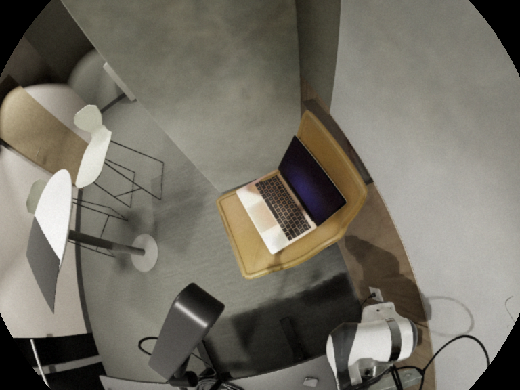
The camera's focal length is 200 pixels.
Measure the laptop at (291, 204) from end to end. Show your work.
Actual size ≈ 30.7 cm
Endpoints: (267, 174), (312, 230)
Size in the image = √((312 - 267)² + (230 - 174)²) = 72 px
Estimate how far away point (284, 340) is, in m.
1.194
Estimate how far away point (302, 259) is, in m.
0.693
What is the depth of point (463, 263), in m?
0.257
